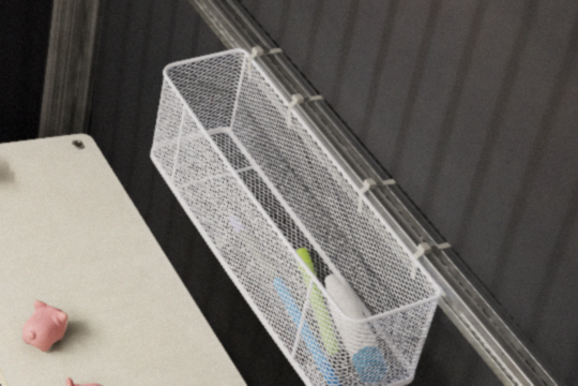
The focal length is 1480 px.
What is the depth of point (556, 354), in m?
1.209
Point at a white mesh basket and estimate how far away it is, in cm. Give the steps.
Position in the image: (171, 143)
Edges: (228, 273), (348, 174)
Apparent span = √((348 − 228)² + (273 − 174)²) = 156 px
True span ≈ 15.0 cm
Depth = focal length × true span ÷ apparent span = 1480 × 15.0 ÷ 156 = 142.3 cm
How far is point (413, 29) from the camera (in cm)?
130.3
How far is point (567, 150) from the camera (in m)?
1.147
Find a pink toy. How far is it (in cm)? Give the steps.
Position in the image: (39, 331)
Edges: (36, 347), (53, 306)
Apparent span = √((53 − 36)² + (347 − 306)²) = 44 px
True span ≈ 3.9 cm
Depth = focal length × true span ÷ apparent span = 1480 × 3.9 ÷ 44 = 131.2 cm
